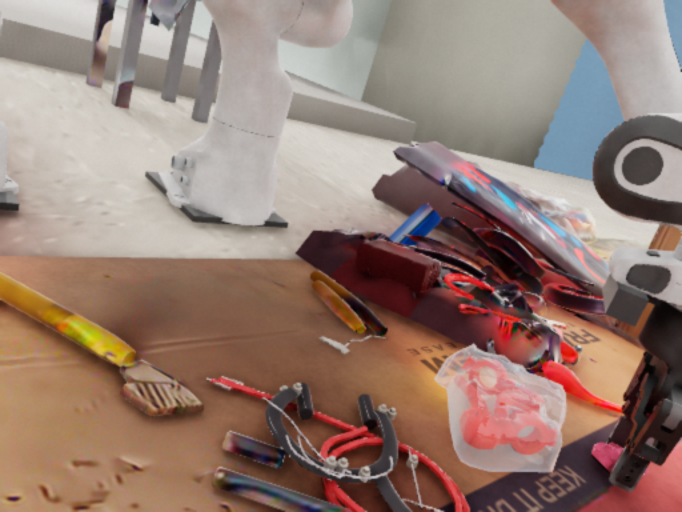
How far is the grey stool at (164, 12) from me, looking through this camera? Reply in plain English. Seen from the camera, the grey stool at (164, 12) lies at a depth of 1306 mm.
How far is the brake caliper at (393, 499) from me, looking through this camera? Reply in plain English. Seen from the camera, the brake caliper at (393, 499) lies at a depth of 409 mm.
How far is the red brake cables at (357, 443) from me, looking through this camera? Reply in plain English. Seen from the camera, the red brake cables at (357, 443) lies at a depth of 462 mm.
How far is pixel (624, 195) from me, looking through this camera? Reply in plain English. Seen from the camera, pixel (624, 195) lies at a depth of 493 mm.
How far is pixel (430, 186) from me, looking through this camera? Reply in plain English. Seen from the camera, pixel (430, 186) lies at a depth of 1276 mm.
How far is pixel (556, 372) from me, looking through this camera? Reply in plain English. Seen from the camera, pixel (556, 372) lies at a depth of 686 mm.
